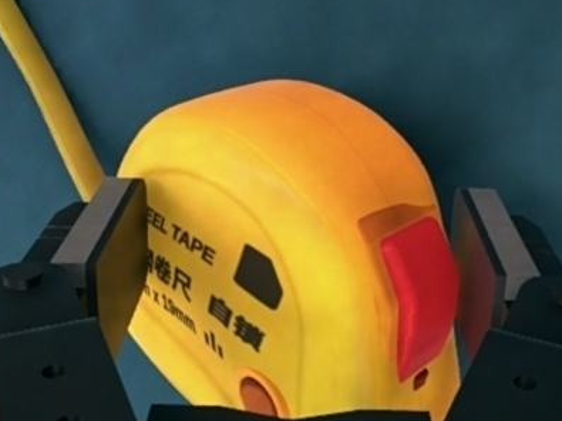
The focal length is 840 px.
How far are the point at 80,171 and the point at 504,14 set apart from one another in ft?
0.369

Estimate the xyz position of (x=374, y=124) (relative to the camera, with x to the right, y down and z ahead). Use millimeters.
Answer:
(17, -16, 150)

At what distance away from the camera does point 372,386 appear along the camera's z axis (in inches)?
5.55

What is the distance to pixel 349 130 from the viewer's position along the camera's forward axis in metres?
0.146

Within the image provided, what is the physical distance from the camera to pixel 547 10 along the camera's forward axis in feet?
0.520

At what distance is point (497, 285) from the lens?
0.403 feet

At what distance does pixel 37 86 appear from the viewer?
8.58 inches

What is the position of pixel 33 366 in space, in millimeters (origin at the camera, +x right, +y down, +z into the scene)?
(-26, 16, 90)

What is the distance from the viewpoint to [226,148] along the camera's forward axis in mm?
141

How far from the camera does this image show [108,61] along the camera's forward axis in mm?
214

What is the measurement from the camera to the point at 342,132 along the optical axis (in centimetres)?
14.4

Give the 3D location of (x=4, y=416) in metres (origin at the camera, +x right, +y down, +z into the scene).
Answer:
(-0.026, 0.019, 0.083)

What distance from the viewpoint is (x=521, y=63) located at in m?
0.164
